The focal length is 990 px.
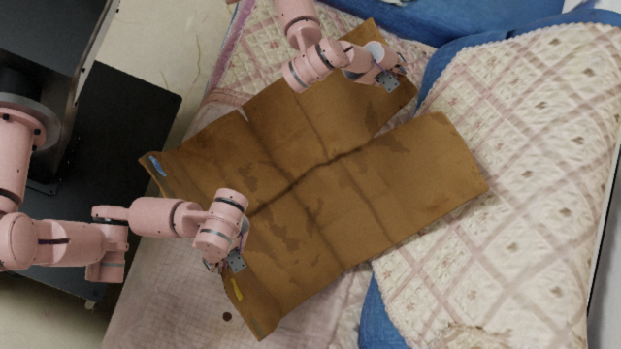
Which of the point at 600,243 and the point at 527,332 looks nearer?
the point at 527,332

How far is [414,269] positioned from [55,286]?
82.6 cm

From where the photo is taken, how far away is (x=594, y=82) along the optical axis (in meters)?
2.168

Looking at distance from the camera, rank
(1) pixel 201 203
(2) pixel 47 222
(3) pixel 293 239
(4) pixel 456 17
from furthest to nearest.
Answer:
1. (4) pixel 456 17
2. (3) pixel 293 239
3. (1) pixel 201 203
4. (2) pixel 47 222

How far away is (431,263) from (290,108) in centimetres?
47.4

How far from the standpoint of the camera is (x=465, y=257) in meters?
2.107

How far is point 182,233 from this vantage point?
5.343 feet

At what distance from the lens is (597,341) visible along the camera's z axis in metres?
2.118

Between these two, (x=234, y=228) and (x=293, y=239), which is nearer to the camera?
(x=234, y=228)

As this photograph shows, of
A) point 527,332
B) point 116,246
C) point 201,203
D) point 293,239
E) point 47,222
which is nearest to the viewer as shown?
point 47,222

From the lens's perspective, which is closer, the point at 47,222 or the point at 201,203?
the point at 47,222

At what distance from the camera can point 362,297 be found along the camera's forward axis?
2.376 meters

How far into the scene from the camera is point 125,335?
2210mm

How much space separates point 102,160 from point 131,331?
0.444m

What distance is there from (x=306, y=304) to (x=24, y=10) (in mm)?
1065

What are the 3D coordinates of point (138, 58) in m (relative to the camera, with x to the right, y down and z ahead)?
(-0.498, -0.336, 2.867)

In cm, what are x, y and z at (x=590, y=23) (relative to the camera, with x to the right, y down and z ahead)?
(63.1, -34.0, 223.5)

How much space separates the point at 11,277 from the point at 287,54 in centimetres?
89.9

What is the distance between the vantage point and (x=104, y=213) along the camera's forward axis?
1718mm

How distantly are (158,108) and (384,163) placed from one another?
0.649 m

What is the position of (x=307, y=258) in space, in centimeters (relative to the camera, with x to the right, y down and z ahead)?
(-0.8, 19.5, 229.7)

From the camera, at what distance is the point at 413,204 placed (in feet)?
7.106

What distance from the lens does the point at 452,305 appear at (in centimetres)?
208.8
